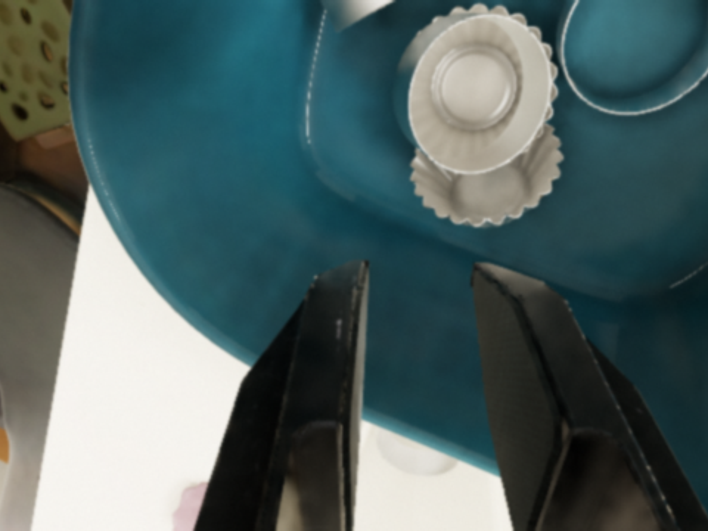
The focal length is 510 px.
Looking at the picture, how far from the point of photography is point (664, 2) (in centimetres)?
16.0

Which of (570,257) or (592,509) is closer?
(592,509)

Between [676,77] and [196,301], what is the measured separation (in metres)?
0.179

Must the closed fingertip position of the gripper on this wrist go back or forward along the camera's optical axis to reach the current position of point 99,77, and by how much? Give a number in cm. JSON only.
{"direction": "forward", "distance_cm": 2.6}

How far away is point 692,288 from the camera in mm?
205

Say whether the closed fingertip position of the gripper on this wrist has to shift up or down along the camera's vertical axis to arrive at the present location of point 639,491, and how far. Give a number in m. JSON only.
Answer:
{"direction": "down", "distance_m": 0.022}

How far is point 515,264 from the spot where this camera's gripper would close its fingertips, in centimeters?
12.5

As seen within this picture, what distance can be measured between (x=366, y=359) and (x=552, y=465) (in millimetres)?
126

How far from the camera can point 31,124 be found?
85.9 cm

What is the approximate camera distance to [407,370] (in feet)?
0.606

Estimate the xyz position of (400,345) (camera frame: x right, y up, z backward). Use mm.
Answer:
(18, -30, -190)

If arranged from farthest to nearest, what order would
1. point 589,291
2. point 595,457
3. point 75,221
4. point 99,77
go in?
point 75,221, point 589,291, point 99,77, point 595,457

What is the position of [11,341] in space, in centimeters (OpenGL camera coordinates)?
(-68.1, -15.1, -104.0)

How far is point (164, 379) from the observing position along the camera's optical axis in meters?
0.334

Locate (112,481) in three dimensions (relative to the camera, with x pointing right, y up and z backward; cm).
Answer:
(-19.6, -17.6, -42.1)

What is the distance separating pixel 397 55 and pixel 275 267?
9.2cm

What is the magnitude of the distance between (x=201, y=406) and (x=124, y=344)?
63 mm

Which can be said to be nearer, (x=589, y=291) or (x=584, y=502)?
(x=584, y=502)

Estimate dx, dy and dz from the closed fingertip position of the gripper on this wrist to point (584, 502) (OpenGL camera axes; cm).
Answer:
(1.4, -2.8, 4.7)

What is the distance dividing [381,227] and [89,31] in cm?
12.7

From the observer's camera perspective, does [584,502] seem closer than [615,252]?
Yes

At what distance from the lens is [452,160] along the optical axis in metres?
0.177

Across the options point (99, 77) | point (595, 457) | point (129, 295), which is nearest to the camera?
point (595, 457)

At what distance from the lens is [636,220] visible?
0.657 feet

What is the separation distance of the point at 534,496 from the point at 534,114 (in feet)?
0.440

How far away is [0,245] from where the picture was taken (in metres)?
0.898

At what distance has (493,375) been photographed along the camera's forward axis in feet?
0.286
